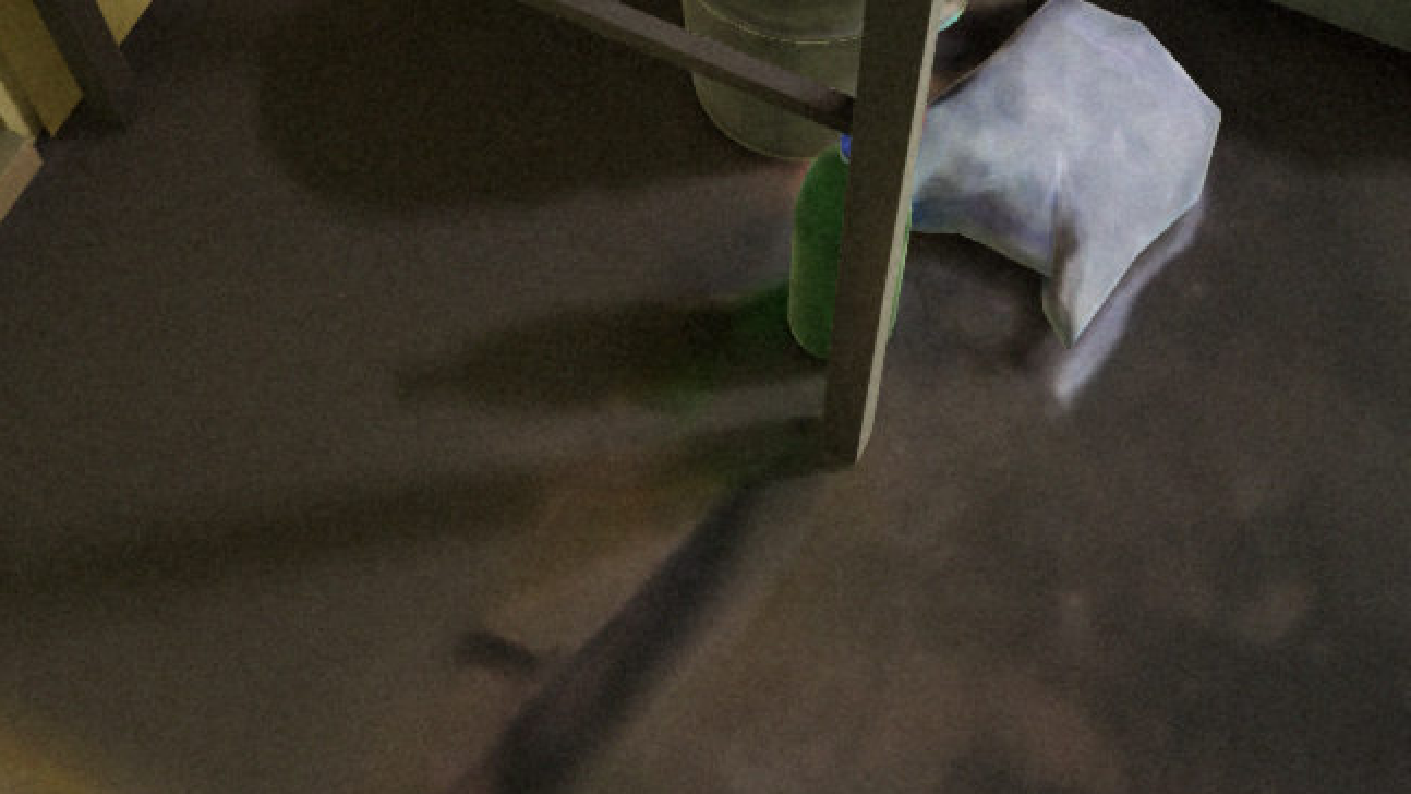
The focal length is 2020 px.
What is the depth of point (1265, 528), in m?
1.832
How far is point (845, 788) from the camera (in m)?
1.761
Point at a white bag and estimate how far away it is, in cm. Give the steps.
Pixel: (999, 153)
Endpoints: (982, 243), (1158, 41)
Apparent span = sqrt((1158 - 982)**2 + (243 - 41)**2) = 268 px
Physical span ~ 27.2 cm
Distance from the camera = focal length * physical span / apparent span = 2020 * 27.2 / 268 = 205.0 cm
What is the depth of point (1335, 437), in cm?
186.3
